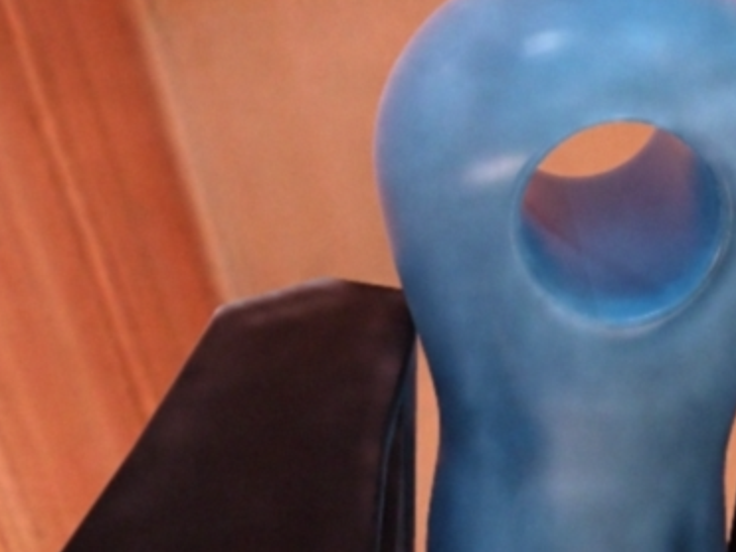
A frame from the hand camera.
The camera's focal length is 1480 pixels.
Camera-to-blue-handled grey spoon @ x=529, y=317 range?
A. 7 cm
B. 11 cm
A. 7 cm

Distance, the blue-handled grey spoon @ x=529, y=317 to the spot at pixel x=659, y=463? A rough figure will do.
1 cm

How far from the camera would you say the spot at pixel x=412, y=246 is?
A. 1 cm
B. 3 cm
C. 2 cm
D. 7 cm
D. 7 cm

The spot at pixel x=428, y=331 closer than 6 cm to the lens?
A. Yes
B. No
B. No

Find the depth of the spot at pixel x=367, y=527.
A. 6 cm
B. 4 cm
A. 6 cm

